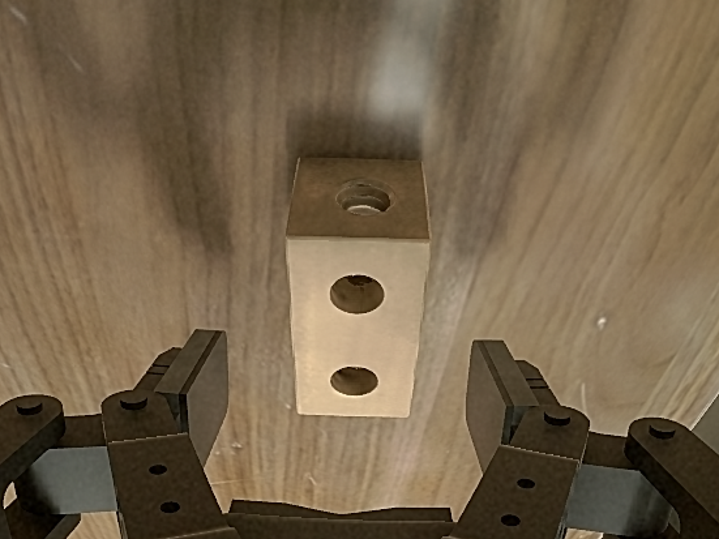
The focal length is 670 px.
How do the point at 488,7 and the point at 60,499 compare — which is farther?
the point at 488,7

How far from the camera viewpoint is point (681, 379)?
0.212m

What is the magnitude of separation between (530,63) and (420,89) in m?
0.025

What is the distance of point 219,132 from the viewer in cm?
15.0

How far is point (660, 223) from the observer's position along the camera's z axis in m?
0.166

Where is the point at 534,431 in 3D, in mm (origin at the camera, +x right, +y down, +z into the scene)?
(30, 28, 108)

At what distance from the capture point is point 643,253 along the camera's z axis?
0.174 m

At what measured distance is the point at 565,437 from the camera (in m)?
0.106

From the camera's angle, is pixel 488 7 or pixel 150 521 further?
pixel 488 7

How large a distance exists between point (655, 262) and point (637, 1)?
3.08 inches

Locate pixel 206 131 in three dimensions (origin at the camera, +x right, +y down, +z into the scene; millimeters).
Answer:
(-36, -32, 150)

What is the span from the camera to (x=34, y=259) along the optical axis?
0.586 feet

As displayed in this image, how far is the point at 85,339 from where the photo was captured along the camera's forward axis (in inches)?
7.95

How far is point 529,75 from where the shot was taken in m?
0.139

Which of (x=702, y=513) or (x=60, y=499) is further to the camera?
(x=60, y=499)

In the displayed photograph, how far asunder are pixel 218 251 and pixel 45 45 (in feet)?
0.231

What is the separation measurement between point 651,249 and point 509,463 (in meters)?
0.107

